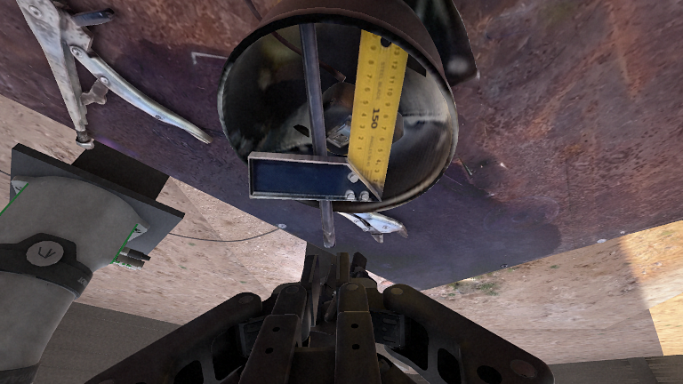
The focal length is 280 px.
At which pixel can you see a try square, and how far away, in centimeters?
(370, 170), 25.1 centimeters

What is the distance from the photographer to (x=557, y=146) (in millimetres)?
348

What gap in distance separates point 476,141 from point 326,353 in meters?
0.33

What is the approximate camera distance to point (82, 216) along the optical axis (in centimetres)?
40.3

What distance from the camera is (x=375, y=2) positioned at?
16.0 cm

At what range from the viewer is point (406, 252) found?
0.58 m

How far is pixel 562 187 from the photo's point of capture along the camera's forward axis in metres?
0.41

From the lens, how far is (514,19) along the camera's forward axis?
24.2cm

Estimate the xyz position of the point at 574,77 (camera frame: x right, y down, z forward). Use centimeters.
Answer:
(23.7, -11.6, 28.0)

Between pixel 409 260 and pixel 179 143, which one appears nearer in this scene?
pixel 179 143

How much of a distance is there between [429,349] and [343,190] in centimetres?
16.8

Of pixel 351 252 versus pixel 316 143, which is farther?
pixel 351 252

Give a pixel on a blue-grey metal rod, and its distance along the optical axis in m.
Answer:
(309, 65), 0.212 m

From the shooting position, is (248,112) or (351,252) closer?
(248,112)

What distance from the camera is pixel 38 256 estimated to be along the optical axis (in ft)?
1.16

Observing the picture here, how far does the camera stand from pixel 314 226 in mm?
513

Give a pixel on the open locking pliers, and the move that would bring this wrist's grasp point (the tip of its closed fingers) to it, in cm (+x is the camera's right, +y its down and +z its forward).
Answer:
(61, 22), offset (-24.4, -19.9, 8.3)

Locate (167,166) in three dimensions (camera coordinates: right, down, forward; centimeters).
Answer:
(-25.6, -3.7, 40.4)

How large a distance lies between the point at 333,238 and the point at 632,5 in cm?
33.2

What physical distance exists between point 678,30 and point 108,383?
44.7 cm
